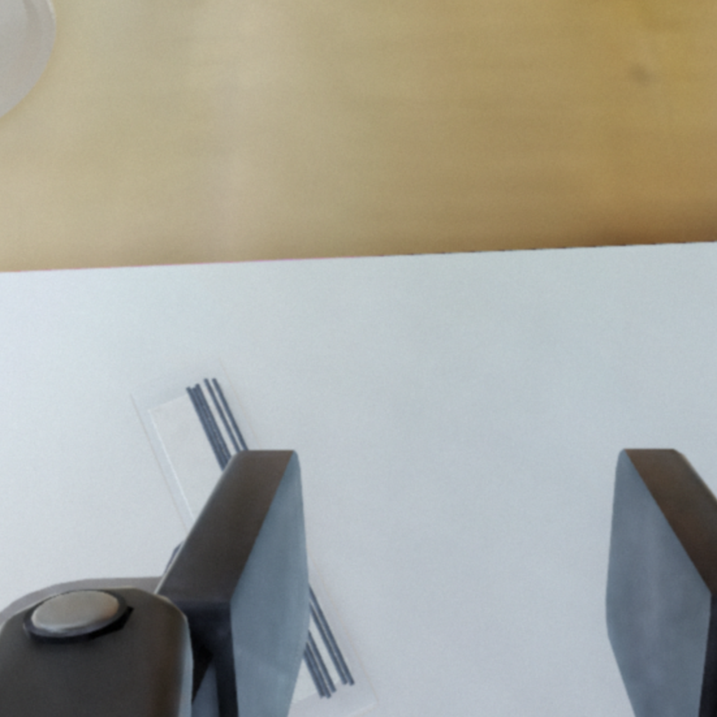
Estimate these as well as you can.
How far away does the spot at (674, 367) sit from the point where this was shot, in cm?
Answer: around 16.7 cm
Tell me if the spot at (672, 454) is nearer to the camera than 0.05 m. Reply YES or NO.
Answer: NO
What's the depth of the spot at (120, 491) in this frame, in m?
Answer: around 0.163 m
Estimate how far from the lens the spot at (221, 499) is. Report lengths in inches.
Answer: around 3.4 in
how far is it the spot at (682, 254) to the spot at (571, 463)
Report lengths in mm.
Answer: around 50 mm
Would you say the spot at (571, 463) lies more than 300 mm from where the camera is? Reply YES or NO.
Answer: NO
